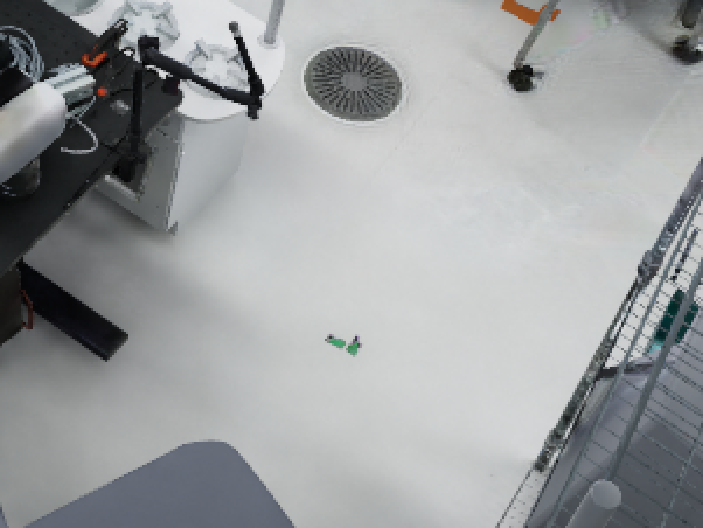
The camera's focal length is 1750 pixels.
camera range to the spot at column 145, row 120 ... 2.9 m
the spot at column 106, row 517 depth from viewpoint ... 2.7 m
the spot at column 253, row 36 z distance from camera ... 3.4 m
the spot at column 386, row 99 camera depth ... 4.0 m
the spot at column 199, row 188 distance to camera ... 3.6 m
camera range to the spot at column 505, row 512 ... 3.3 m
depth at the spot at column 164, row 129 ... 3.3 m
